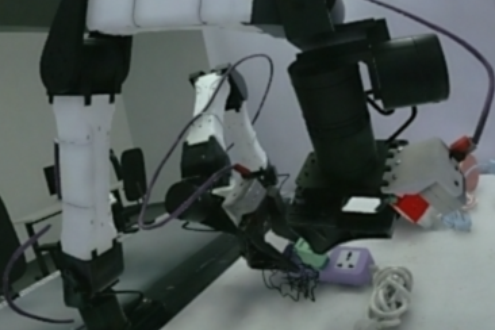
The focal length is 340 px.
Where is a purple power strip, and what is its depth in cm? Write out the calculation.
Pixel: (340, 265)
Endpoints: (328, 262), (377, 268)
Apparent size = √((377 − 328)² + (268 − 262)²) = 49 px
Physical size ≈ 7.6 cm
Depth = focal length × physical size / apparent size = 340 × 7.6 / 49 = 52.7 cm
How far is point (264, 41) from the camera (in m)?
1.114
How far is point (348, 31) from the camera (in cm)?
22.3
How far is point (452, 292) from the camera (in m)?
0.412
